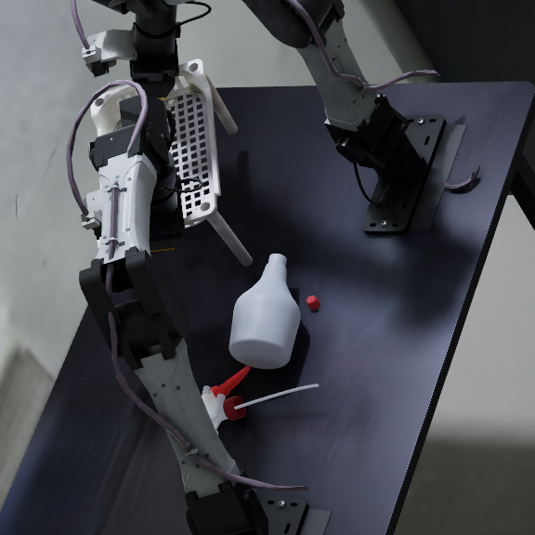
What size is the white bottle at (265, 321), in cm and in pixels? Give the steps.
True size ≈ 16.2 cm
Opposite edges: (260, 368), (274, 253)
Apparent size = √((274 - 260)² + (368 - 253)²) = 116 px
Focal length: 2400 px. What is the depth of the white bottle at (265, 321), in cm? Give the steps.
Depth = focal length × true size / apparent size = 2400 × 16.2 / 116 = 335.2 cm
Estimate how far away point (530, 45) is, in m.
4.376
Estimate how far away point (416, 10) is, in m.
4.578
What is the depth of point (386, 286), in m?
3.243
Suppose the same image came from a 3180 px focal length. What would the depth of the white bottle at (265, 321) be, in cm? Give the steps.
Depth = focal length × true size / apparent size = 3180 × 16.2 / 116 = 444.1 cm
